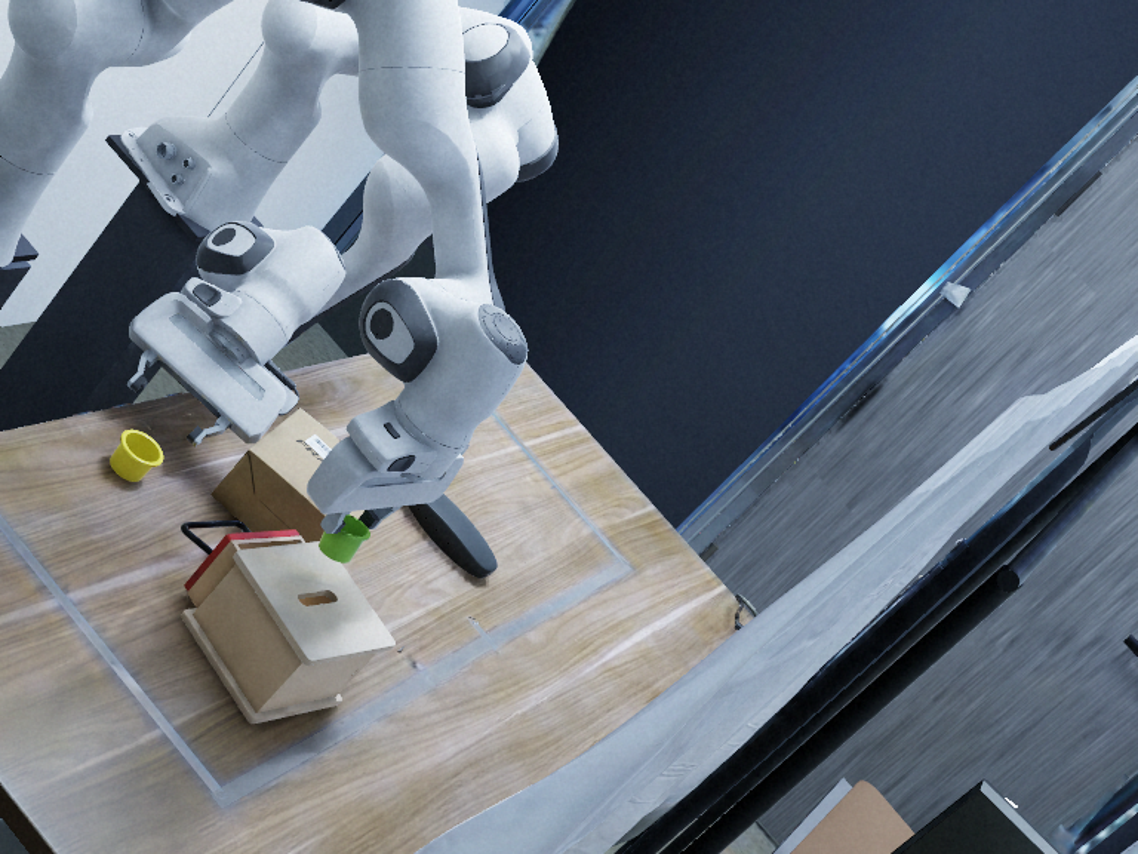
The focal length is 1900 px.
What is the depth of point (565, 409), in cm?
305.9
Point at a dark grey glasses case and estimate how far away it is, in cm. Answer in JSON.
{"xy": [455, 533], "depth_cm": 248.1}
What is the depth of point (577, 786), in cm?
161.9
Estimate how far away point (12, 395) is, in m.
2.847
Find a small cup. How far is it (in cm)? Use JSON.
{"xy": [340, 546], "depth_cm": 203.2}
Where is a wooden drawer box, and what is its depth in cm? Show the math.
Location: (258, 616)
Endpoints: (214, 520), (337, 705)
Apparent size = sqrt((337 - 214)**2 + (705 - 520)**2) = 222 px
True size ~ 25.0 cm
Distance from the camera = focal length * true size / apparent size = 1900 * 25.0 / 222 = 214.0 cm
